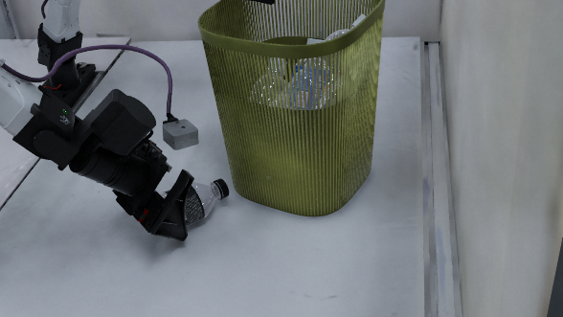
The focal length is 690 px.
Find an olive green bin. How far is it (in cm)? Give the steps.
Location: (312, 169)
Edge pixels: (212, 87), (376, 101)
Apparent size = sqrt((376 - 212)^2 + (101 - 87)^2) = 165 px
True size ≈ 24.8 cm
Depth = focal length * true size / apparent size = 690 * 24.8 / 165 = 103.7 cm
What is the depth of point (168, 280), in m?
0.991
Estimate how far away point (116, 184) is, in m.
0.962
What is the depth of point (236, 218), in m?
1.088
